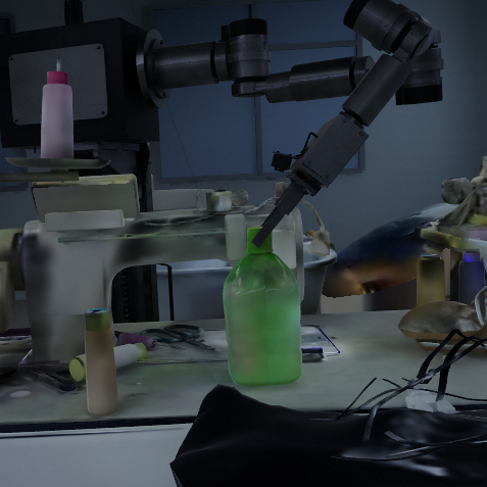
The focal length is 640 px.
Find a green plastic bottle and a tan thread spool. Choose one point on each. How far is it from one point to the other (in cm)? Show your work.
Green plastic bottle: at (254, 352), depth ≈ 81.8 cm
Tan thread spool: at (96, 319), depth ≈ 74.6 cm
Gap in the image plane ≈ 20.1 cm
Depth gap = 81.8 − 74.6 = 7.2 cm
Straight-line distance = √(gap in the image plane² + depth gap²) = √(20.1² + 7.2²) = 21.4 cm
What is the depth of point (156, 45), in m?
1.258
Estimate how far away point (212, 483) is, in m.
0.496
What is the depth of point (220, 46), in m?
1.213
